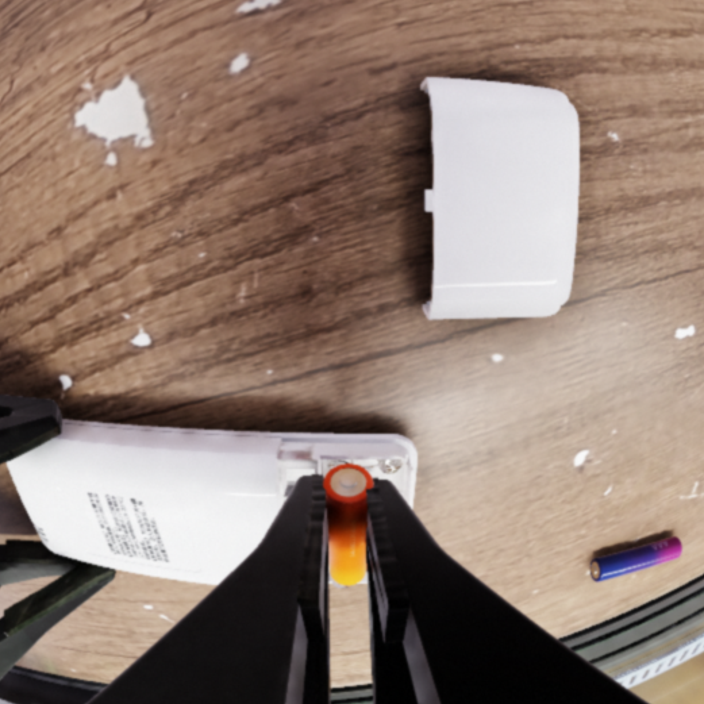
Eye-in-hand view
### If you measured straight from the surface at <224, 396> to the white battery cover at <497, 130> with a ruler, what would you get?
0.094 m

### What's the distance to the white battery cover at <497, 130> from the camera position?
0.079 m

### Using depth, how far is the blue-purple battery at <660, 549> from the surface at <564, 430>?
0.087 m

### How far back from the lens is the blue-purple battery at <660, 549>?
0.139 m

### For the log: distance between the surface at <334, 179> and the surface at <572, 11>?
0.077 m

